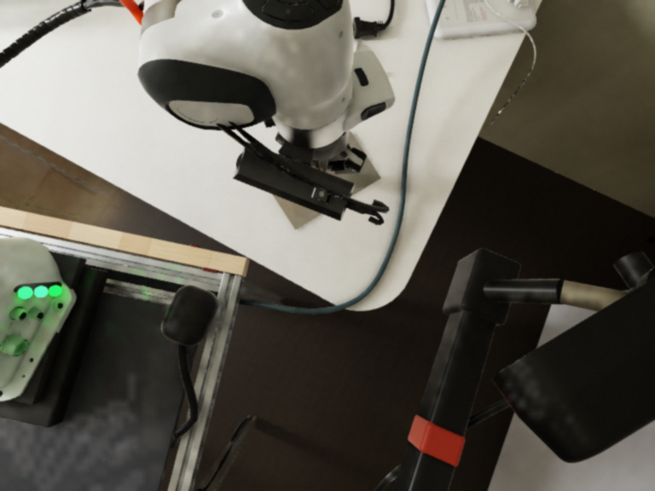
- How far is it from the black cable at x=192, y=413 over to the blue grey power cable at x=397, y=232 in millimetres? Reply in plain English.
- The distance is about 399 millimeters.
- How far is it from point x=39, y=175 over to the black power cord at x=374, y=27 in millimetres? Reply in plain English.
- The distance is about 1335 millimeters.
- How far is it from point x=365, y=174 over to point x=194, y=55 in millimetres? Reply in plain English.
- The distance is about 381 millimeters.
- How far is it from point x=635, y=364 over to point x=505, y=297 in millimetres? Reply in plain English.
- The distance is about 93 millimeters.
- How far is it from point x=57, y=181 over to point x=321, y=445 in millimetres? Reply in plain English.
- The distance is about 1299 millimeters.
